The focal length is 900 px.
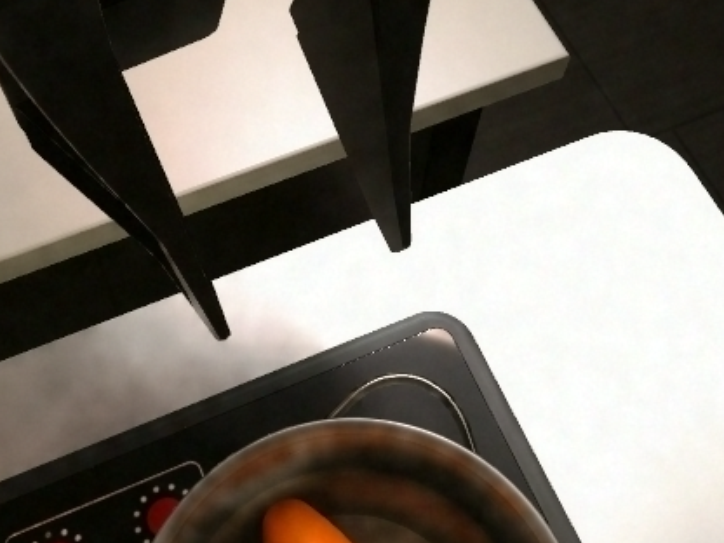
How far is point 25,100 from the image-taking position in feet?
0.702

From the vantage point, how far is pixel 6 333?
901 millimetres

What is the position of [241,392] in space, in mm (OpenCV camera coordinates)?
(-42, 42, 312)

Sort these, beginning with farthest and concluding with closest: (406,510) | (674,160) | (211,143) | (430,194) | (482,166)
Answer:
(482,166) → (430,194) → (211,143) → (674,160) → (406,510)

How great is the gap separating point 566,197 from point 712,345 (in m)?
0.076

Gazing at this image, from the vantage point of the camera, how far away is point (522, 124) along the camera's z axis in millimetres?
1028

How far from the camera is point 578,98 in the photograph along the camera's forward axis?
1045 millimetres

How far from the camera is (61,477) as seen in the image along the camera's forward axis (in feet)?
0.977

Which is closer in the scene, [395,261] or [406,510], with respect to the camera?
[406,510]

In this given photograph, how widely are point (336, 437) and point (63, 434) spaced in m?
0.108

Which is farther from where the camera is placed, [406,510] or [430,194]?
[430,194]

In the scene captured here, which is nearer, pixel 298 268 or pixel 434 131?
pixel 298 268

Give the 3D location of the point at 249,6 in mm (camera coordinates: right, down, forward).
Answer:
(-68, -161, 538)

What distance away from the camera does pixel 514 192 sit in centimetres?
35.3

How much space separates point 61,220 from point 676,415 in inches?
12.63

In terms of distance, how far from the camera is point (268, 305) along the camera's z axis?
0.329 m

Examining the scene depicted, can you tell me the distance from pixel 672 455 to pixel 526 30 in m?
0.305

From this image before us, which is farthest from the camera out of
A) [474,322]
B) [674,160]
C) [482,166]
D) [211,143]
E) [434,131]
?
[482,166]

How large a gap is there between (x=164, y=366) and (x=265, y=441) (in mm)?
80

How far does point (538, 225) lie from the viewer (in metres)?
0.347

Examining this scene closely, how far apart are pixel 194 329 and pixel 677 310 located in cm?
17.7

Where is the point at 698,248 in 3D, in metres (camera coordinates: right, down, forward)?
(0.127, -0.009, 0.346)

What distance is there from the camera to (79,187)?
238 millimetres
